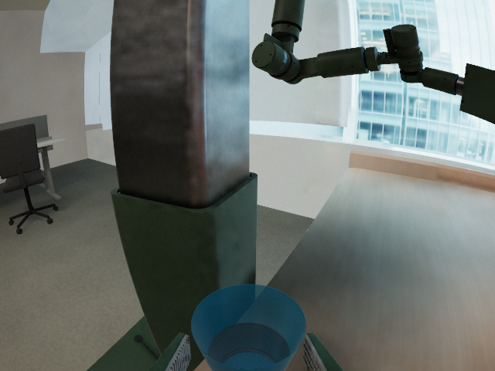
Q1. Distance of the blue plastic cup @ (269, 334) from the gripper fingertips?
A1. Roughly 25 mm

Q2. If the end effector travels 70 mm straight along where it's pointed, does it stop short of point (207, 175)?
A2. No

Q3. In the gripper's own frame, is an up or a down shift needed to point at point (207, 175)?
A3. Up

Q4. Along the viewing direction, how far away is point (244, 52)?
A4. Roughly 257 mm

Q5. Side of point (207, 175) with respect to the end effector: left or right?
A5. Left

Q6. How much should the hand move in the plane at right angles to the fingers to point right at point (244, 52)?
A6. 2 mm left, then 288 mm up

